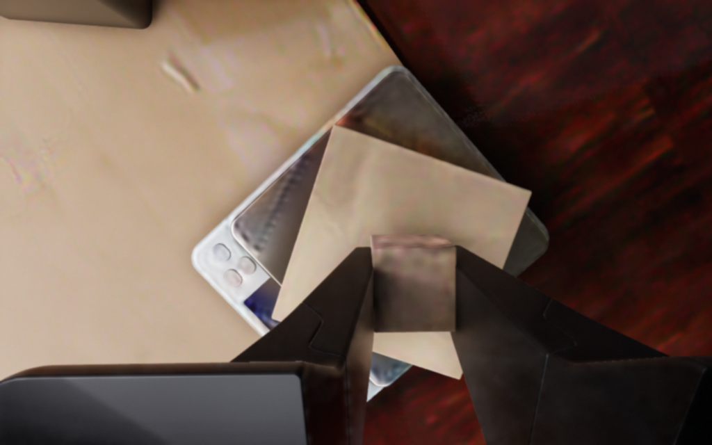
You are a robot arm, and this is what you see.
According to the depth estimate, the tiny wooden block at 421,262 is 4 inches from the camera.
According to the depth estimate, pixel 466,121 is 8 inches from the camera.
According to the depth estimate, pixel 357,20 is 8 inches from the camera.
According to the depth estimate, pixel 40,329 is 8 inches from the camera.
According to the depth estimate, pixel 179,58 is 8 inches from the camera.
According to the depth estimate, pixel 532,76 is 8 inches from the camera.
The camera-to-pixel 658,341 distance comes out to 9 inches.
